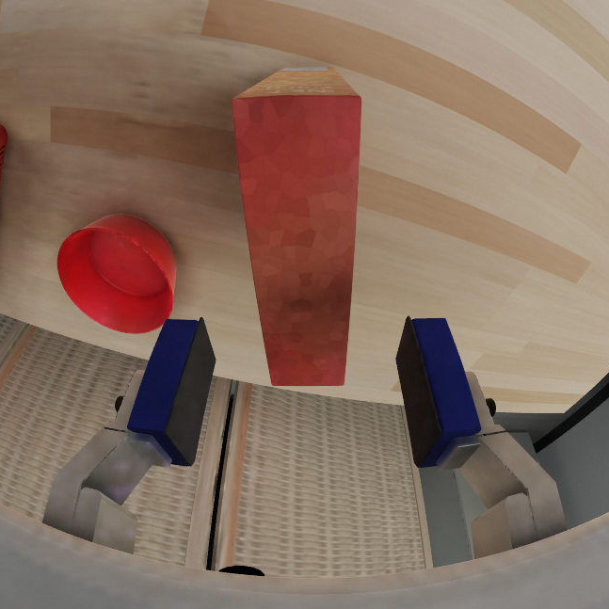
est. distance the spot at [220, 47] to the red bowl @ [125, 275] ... 23 centimetres
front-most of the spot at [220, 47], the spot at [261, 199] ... the spot at [261, 199]
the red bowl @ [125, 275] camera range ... 32 centimetres
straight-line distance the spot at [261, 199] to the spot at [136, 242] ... 19 centimetres
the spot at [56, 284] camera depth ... 33 centimetres
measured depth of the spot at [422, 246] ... 29 centimetres
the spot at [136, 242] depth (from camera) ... 24 centimetres
